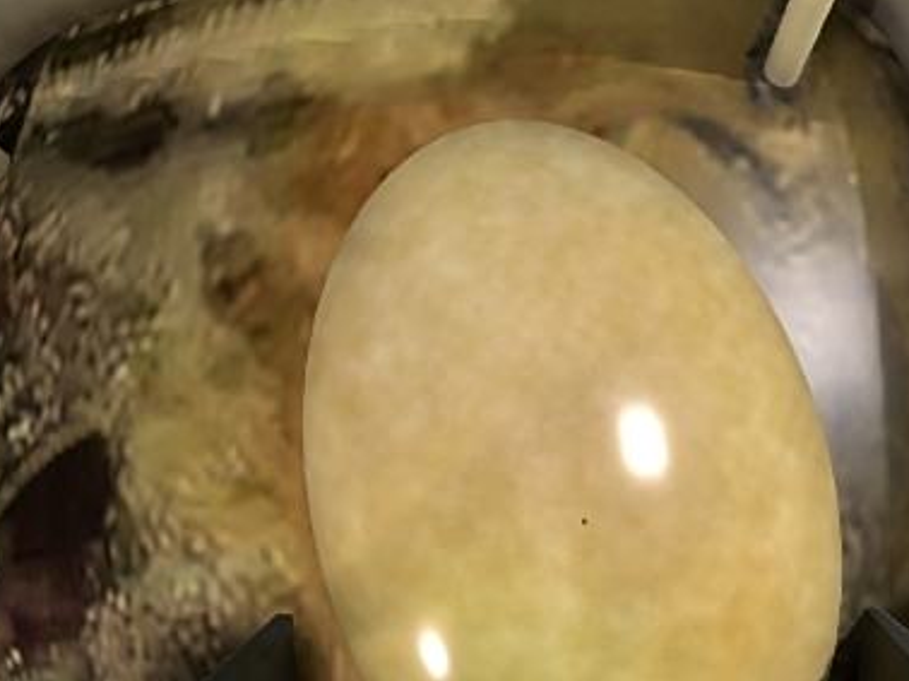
Along the line the hand is pointing, how far ahead of the fingertips does pixel (x=688, y=200) lie in mm? Just the number. 40
sideways move needed to align with pixel (x=220, y=453) in mm? Just the number. Count right as positive. -62
Tell me whether the jaws would still fall short of pixel (x=830, y=51) once pushed 80 mm along their axis. no
How far forward must the end effector still travel before its fingertips draw even with pixel (x=220, y=453) in mm? Just the number. 15
